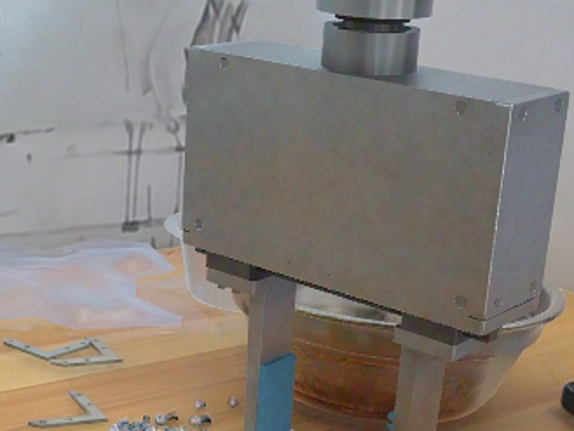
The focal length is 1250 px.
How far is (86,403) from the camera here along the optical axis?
0.662m

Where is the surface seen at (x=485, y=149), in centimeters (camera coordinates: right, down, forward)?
(6.7, -2.2, 43.0)

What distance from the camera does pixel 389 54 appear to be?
46.1 cm

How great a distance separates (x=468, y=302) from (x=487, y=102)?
0.071 m

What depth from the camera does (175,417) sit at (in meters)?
0.656

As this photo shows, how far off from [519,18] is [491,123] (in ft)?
2.002

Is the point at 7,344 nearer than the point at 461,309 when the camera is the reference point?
No

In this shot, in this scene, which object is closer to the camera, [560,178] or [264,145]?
[264,145]

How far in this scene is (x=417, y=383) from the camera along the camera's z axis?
48.0 cm

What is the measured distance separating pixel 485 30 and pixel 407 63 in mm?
591

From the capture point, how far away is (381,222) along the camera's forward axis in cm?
46.1

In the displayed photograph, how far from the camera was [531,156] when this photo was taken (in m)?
0.441

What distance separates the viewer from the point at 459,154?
43.6cm

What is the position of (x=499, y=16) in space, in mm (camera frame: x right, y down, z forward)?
(170, -159, 1027)

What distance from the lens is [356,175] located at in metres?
0.464

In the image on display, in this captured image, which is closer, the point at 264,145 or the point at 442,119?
the point at 442,119

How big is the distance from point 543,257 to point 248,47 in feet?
0.471
